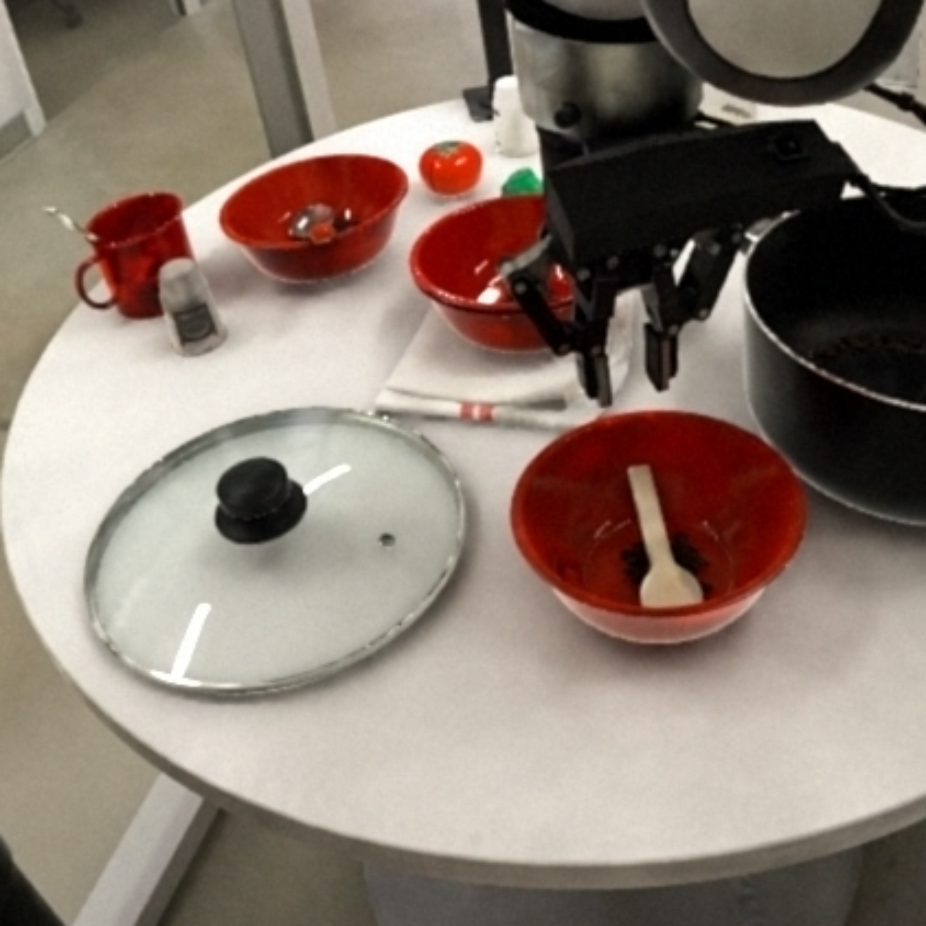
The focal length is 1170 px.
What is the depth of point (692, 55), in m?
0.37
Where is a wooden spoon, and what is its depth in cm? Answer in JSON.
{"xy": [679, 582], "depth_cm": 61.9}
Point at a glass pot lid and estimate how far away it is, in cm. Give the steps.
Location: (281, 512)
Edges: (88, 613), (460, 489)
Apparent span = √((460 − 88)² + (613 − 489)²) = 392 px
Physical span ≈ 24.2 cm
Depth = focal length × physical span / apparent span = 1170 × 24.2 / 392 = 72.2 cm
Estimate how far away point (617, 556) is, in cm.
67.0
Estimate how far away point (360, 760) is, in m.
0.61
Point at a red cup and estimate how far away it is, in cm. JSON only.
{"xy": [130, 284], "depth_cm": 92.1}
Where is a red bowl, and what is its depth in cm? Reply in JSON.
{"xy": [707, 501], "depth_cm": 67.3}
